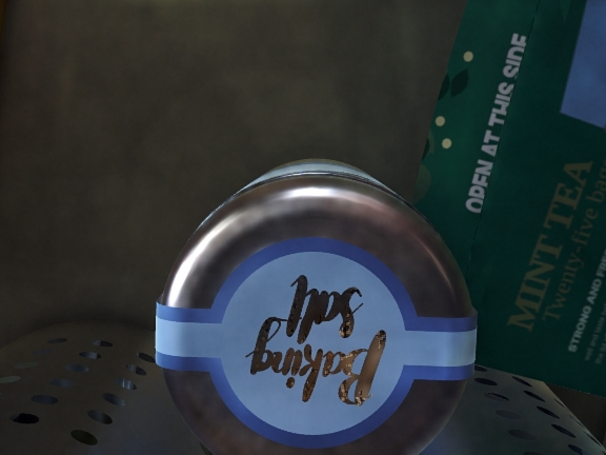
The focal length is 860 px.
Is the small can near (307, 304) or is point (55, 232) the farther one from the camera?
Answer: Point (55, 232).
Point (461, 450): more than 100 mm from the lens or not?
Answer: Yes.
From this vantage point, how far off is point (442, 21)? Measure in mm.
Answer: 300 mm.
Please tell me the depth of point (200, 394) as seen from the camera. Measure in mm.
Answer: 171 mm.
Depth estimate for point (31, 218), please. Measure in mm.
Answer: 309 mm.
